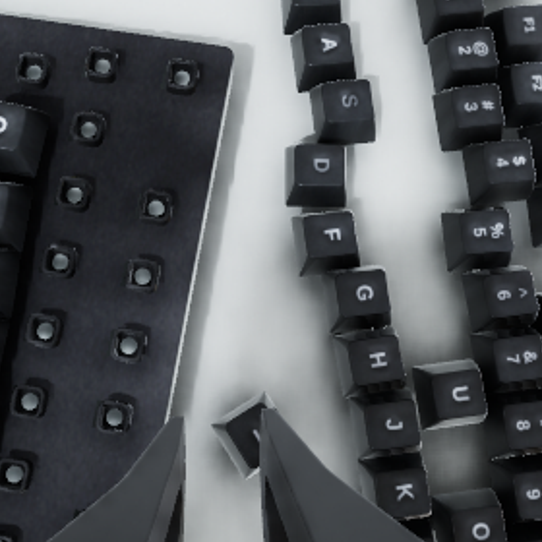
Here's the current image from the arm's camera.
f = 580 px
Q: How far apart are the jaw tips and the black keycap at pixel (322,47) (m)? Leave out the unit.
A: 0.117
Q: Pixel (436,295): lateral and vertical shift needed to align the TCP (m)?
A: right by 0.065 / up by 0.006
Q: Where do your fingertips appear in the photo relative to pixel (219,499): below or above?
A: above
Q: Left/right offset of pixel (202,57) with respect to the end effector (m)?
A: left by 0.005
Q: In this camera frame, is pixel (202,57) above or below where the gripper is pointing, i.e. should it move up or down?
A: up
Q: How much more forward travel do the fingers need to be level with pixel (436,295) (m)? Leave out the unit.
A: 0.057
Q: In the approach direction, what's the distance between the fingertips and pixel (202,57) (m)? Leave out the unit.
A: 0.082
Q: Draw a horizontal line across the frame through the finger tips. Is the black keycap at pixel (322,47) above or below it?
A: above
